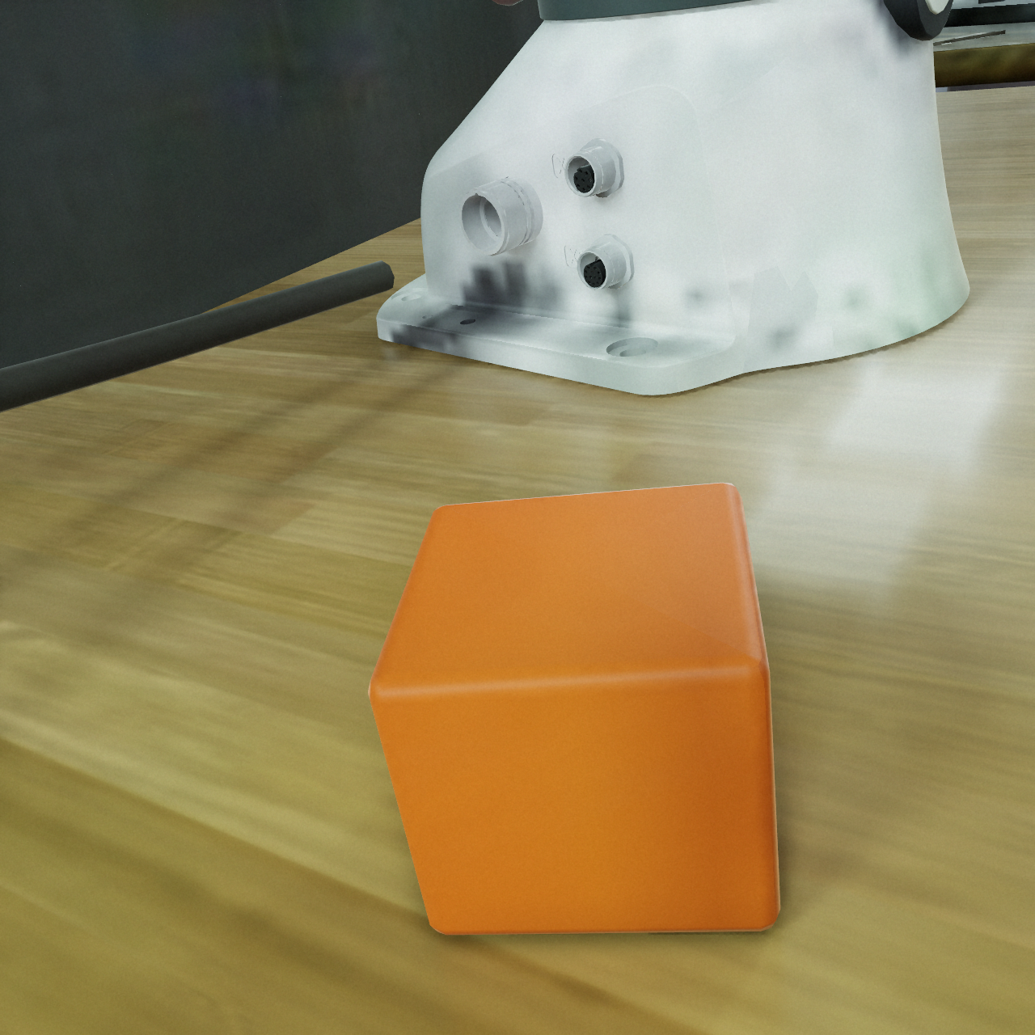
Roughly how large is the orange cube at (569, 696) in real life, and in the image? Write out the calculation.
Physical span ≈ 6.6 cm
Edges: (560, 495), (580, 932)
Apparent span = sqrt((580 - 560)^2 + (932 - 495)^2) = 437 px
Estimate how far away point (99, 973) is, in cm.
16.4
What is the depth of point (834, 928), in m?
0.151
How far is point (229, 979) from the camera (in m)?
0.159
